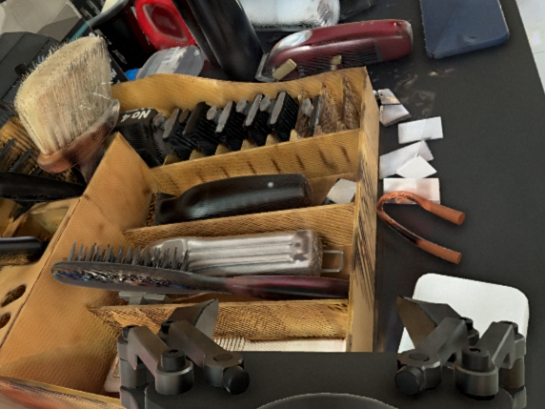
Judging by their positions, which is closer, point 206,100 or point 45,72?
point 45,72

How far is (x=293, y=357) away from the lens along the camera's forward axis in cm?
14.2

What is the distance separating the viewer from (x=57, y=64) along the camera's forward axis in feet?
1.189

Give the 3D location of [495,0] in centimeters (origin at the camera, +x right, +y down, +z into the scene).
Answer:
(23.8, -21.8, 49.6)

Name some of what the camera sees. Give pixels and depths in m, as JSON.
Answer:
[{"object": "black cylinder", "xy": [229, 49], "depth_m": 0.555}, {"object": "beige bristle brush", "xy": [72, 82], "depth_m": 0.365}, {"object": "hairbrush", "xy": [282, 288], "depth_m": 0.339}]

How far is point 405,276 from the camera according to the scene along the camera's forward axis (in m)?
0.352

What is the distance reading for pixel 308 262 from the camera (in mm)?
352

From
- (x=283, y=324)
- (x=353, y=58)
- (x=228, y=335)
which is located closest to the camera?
(x=283, y=324)

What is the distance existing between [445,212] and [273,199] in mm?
140

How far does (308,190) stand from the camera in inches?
16.21

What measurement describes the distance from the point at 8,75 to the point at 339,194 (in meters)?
0.378

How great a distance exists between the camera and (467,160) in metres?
0.394

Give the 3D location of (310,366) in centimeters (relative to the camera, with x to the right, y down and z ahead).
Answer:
(1.1, 4.6, 13.6)

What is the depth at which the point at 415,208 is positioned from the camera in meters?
0.385

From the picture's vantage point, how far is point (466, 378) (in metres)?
0.117

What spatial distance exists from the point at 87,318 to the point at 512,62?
44.9cm

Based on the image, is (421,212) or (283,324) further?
(421,212)

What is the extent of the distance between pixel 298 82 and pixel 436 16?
19.2cm
